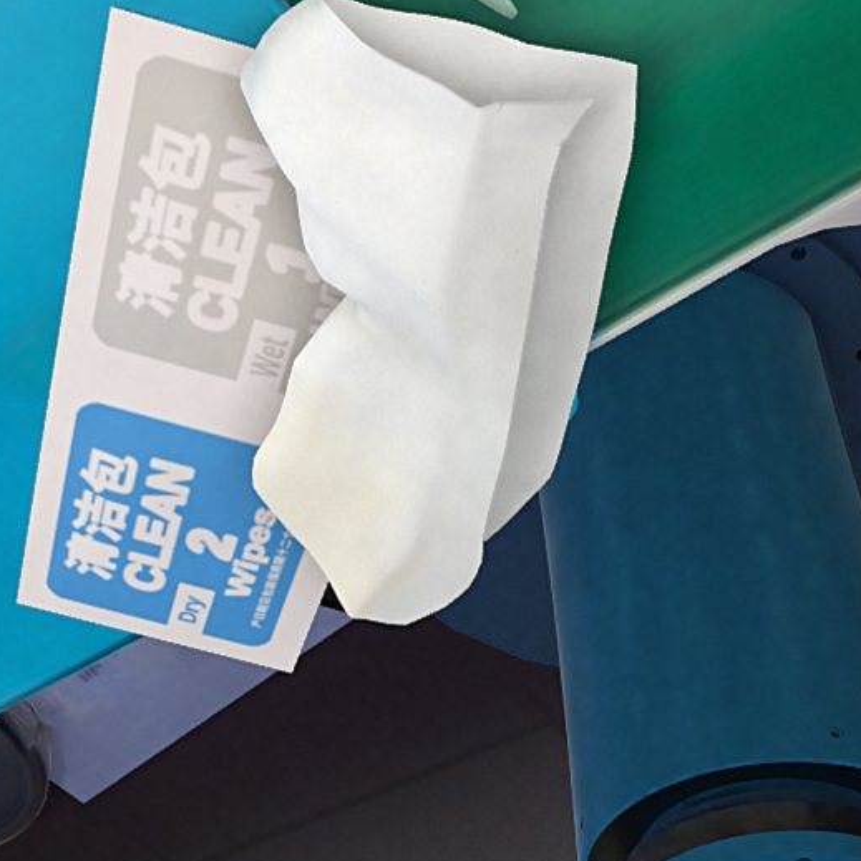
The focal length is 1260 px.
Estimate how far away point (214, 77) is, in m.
0.138
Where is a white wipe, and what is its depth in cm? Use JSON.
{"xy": [506, 196], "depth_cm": 13.2}
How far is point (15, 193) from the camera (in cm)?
15.1
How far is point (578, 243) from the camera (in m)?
0.146
